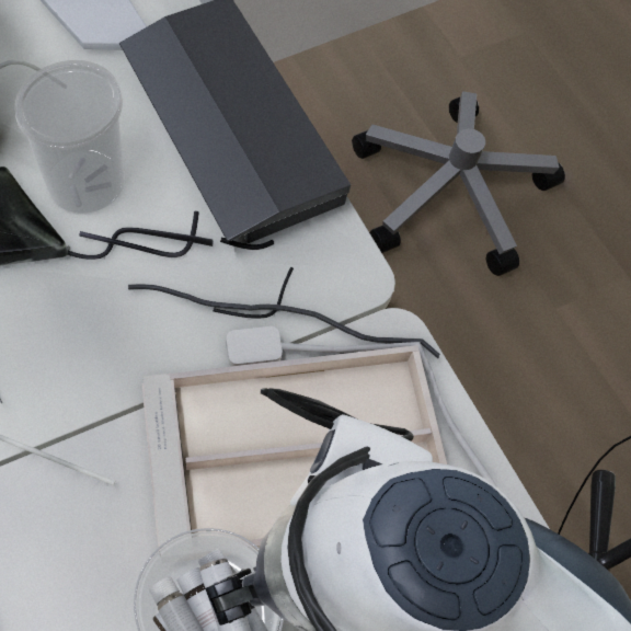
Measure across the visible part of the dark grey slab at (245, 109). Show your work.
True span ≈ 14.8 cm
Edge pixels: (176, 148), (289, 86)
Span in pixels = √((289 − 176)² + (148 − 86)²) = 129 px
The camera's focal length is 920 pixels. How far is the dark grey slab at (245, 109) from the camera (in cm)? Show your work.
Depth = focal length × true span ÷ span in pixels = 920 × 14.8 ÷ 129 = 105.6 cm
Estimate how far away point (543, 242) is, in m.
1.832
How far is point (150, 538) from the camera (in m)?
0.883
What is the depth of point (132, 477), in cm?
91.0
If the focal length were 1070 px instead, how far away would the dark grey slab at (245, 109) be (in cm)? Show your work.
Depth = focal length × true span ÷ span in pixels = 1070 × 14.8 ÷ 129 = 122.8 cm
